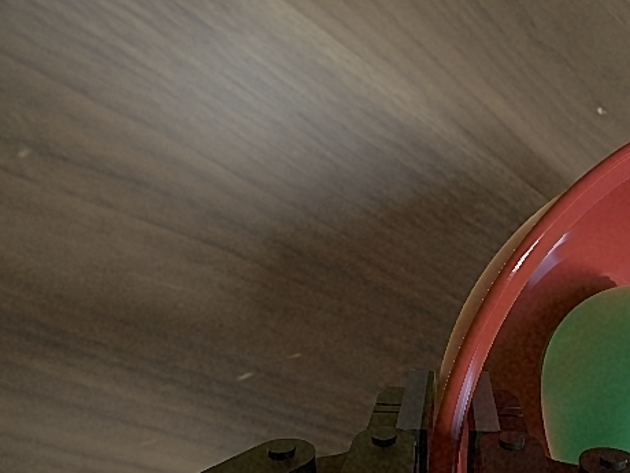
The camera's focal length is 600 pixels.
The distance from the camera to the surface at (563, 161) is 9.5 inches.
Straight-line distance, the surface at (362, 418) to the surface at (507, 263): 5.4 inches.
The surface at (78, 139) lies at roughly 7.8 inches from the camera.
For the surface at (15, 19) versus the surface at (610, 129), closer to the camera is the surface at (15, 19).
From where the picture was taken, the surface at (507, 263) is about 4.5 inches away.
The depth at the surface at (218, 100) is 8.1 inches.
